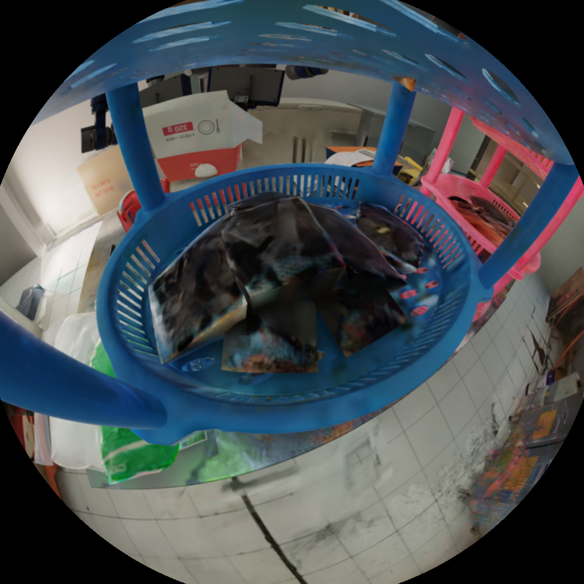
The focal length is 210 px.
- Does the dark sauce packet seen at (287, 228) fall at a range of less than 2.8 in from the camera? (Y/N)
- N
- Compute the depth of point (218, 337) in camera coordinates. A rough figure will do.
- 4 in
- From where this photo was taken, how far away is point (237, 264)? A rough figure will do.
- 4 in
